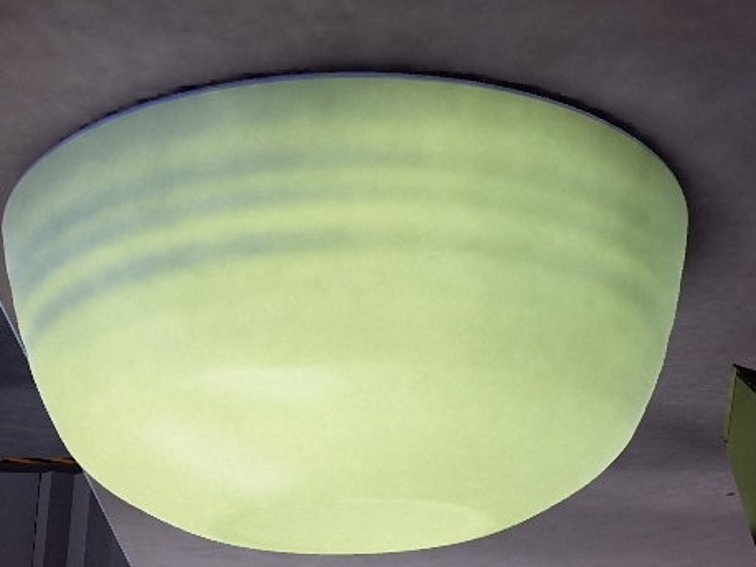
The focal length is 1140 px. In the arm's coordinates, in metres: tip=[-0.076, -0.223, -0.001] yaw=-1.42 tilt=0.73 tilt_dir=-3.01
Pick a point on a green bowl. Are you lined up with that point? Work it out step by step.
Green bowl: pixel (189, 257)
Going straight down, the gripper lands at: (343, 10)
Error right in the image ~ -0.024 m
Error up in the image ~ -0.025 m
Image right, in the arm's axes = (cos(yaw), sin(yaw)) = (cos(-1.42), sin(-1.42)) = (0.150, -0.989)
Image up, in the arm's axes = (-sin(yaw), cos(yaw)) = (0.989, 0.150)
Move = error right * image right + error up * image up = -0.024 * (0.150, -0.989) + (-0.025) * (0.989, 0.150) = (-0.028, 0.020) m
New position = tip + move = (-0.076, -0.223) + (-0.028, 0.020) = (-0.104, -0.203) m
Distance to move = sqrt((-0.028)**2 + 0.020**2) = 0.034 m
Lined up (within 0.02 m)? 0.034 >= 0.02, so no
